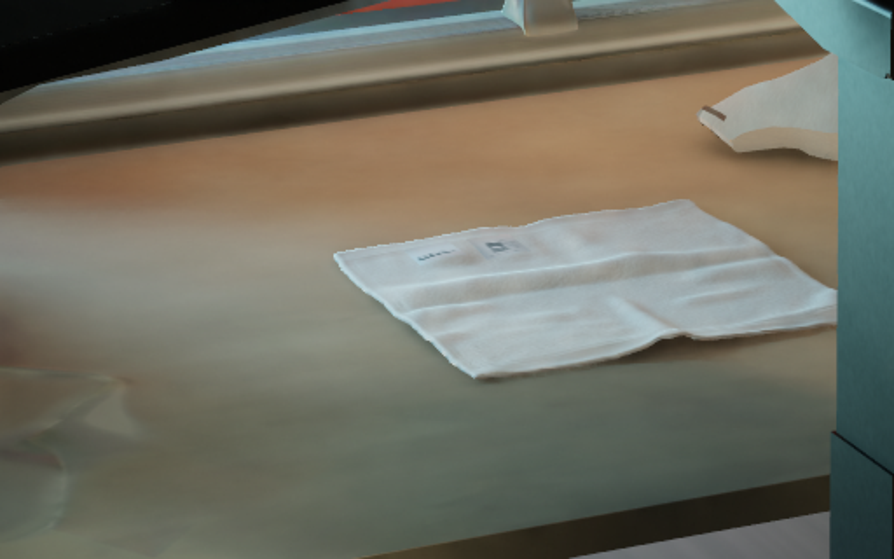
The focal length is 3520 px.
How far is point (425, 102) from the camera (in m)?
3.078
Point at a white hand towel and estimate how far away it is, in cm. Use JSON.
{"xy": [486, 297], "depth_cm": 257.2}
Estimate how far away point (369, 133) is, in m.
2.997
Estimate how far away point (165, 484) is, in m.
2.252
